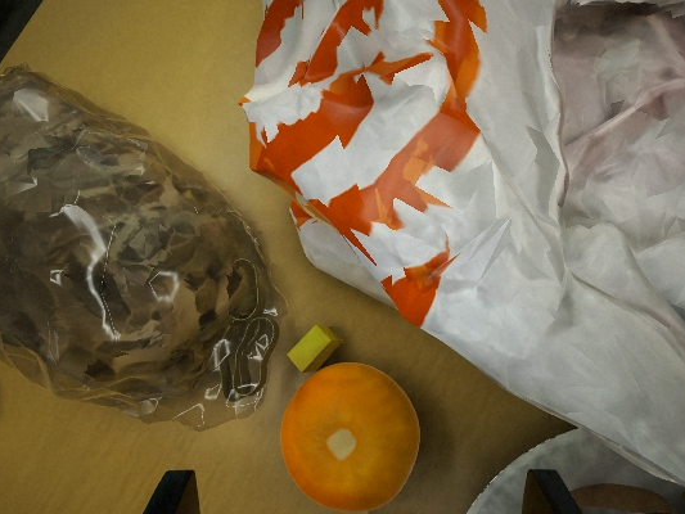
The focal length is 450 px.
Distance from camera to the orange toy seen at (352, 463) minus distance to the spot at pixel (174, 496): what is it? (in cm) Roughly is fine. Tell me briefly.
Roughly 11 centimetres farther from the camera.

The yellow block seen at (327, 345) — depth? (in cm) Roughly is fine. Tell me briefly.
27 centimetres from the camera.

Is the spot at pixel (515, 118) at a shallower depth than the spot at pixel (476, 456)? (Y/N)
Y

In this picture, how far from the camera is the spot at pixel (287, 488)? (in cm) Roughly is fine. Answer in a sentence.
The depth is 28 centimetres.

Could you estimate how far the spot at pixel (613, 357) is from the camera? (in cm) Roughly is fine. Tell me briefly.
Depth: 17 centimetres.

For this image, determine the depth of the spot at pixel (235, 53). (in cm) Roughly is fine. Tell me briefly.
Somewhere near 36 centimetres.

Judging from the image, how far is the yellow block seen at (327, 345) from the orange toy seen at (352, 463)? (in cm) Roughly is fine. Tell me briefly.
Around 7 centimetres.

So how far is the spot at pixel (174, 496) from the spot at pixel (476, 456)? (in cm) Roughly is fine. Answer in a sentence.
My estimate is 21 centimetres.

